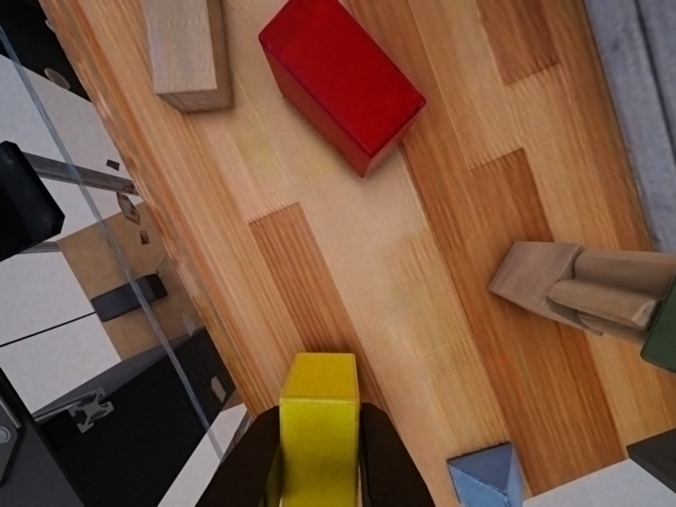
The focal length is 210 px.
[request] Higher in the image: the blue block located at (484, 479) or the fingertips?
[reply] The fingertips.
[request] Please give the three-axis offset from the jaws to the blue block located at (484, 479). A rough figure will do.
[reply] 8 cm right / 5 cm down / 1 cm forward.
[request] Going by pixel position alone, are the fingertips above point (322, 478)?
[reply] Yes.
